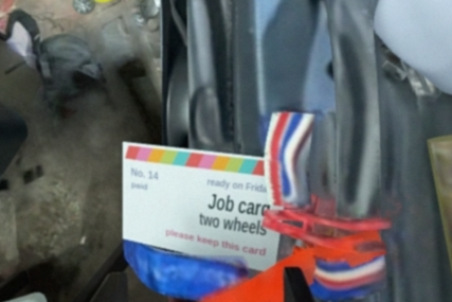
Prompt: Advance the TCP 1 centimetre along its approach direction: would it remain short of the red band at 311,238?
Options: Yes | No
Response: Yes

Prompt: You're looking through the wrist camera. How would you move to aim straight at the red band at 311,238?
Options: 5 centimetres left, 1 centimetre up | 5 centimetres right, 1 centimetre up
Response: 5 centimetres right, 1 centimetre up

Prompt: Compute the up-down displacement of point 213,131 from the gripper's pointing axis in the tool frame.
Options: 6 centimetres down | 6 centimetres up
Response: 6 centimetres up

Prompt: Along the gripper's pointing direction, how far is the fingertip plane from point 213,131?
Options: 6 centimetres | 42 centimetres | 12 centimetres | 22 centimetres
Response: 6 centimetres

